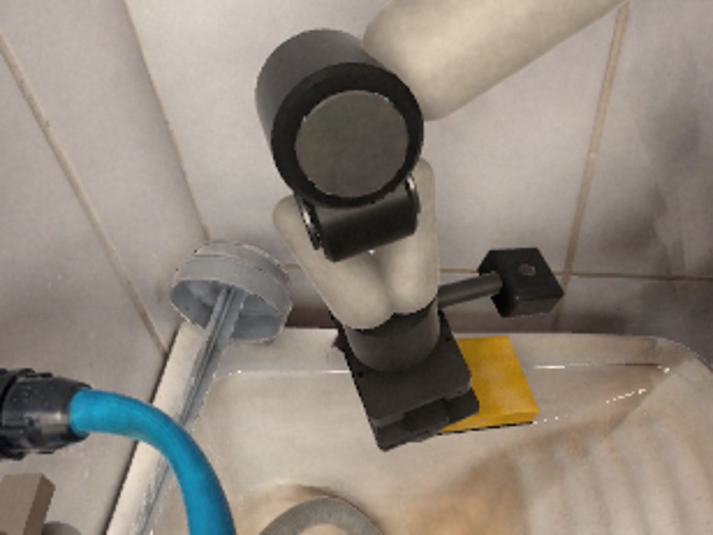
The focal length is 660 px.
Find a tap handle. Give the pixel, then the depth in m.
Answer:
(10, 517), 0.191 m

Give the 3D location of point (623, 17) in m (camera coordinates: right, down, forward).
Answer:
(0.191, -0.180, 0.453)

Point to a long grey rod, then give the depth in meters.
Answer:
(253, 306), 0.593 meters

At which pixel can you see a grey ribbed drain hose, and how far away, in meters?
(320, 506), 0.627 meters

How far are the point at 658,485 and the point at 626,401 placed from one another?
0.077m

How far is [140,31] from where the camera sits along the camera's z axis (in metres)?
0.517

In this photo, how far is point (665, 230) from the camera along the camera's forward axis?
1.950ft

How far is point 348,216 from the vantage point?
31.8 centimetres

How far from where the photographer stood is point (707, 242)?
59.8cm

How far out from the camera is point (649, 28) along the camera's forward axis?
1.496ft

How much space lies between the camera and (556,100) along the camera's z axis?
0.509 m

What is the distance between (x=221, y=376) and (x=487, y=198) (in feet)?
0.915

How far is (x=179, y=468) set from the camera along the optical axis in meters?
0.214

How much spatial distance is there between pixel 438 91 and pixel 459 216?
0.351 metres

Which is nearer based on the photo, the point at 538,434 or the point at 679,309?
the point at 538,434

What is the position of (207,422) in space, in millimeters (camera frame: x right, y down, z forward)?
(-123, 130, 568)

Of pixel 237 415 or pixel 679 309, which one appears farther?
pixel 679 309

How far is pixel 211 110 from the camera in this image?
0.561 m

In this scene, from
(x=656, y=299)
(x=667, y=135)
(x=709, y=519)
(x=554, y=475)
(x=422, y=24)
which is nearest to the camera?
(x=422, y=24)

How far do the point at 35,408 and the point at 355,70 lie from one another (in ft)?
0.533
